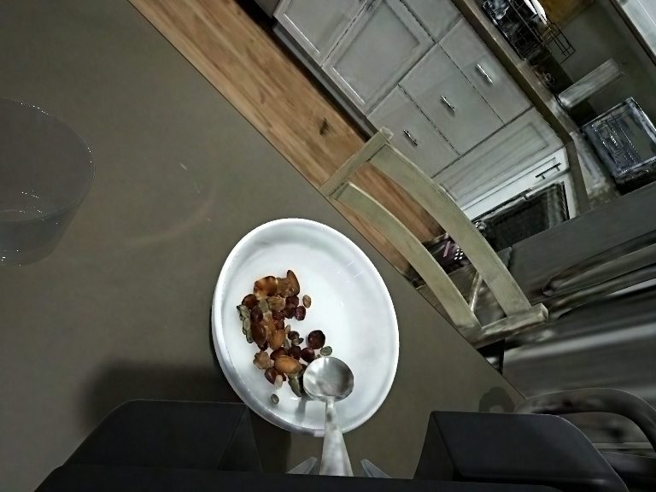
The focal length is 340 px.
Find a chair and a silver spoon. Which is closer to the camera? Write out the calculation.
Chair: pixel (518, 318), depth ≈ 61.5 cm
Silver spoon: pixel (324, 371), depth ≈ 27.8 cm
Depths: 27.8 < 61.5
Closer: silver spoon
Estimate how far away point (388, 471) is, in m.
0.313
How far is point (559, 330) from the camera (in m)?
0.843
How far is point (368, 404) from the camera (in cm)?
25.4
